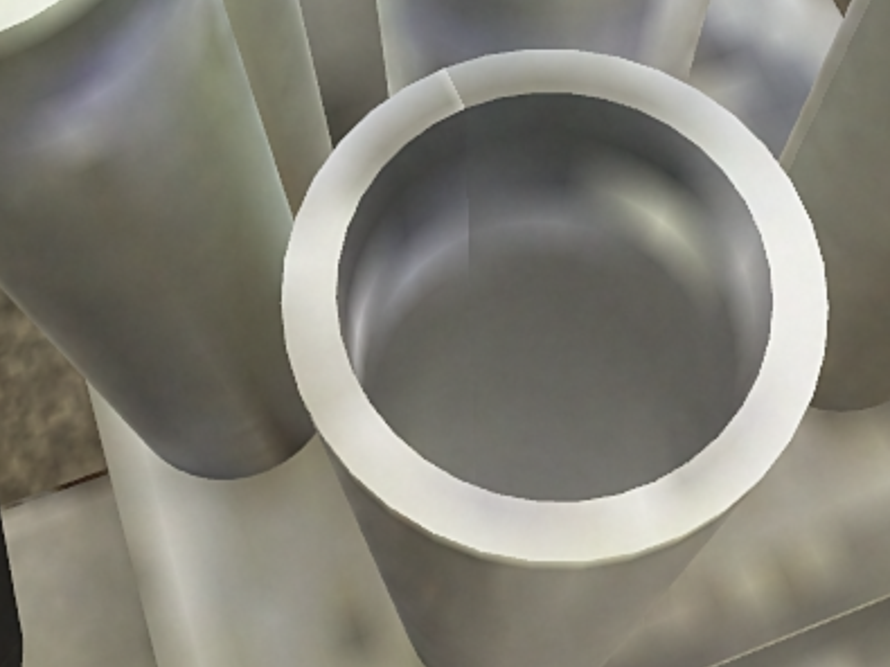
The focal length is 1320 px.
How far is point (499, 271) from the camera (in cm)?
15.1
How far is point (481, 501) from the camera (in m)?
0.099
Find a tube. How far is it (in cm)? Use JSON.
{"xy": [584, 296], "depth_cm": 15.6}
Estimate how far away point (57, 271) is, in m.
0.163
